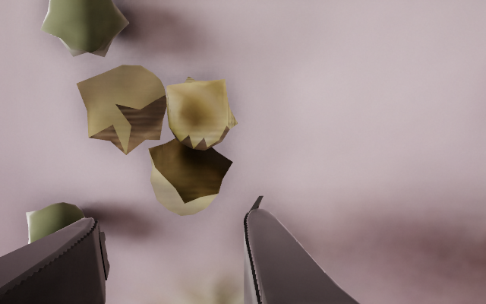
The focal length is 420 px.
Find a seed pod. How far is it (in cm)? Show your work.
Pixel: (175, 165)
Edge pixels: (150, 160), (218, 192)
Size in the image = sqrt((218 - 150)^2 + (192 - 160)^2) = 75 px
Physical size: about 1.5 cm
Depth = focal length * physical size / size in the image = 420 * 1.5 / 75 = 8.4 cm
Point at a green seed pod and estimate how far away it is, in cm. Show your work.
Pixel: (89, 20)
Edge pixels: (41, 28), (123, 28)
Size in the image = 123 - 41 = 82 px
Physical size: about 1.3 cm
Depth = focal length * physical size / size in the image = 420 * 1.3 / 82 = 6.7 cm
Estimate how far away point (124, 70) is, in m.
0.073
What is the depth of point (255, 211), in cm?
7.1
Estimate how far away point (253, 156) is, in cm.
9.0
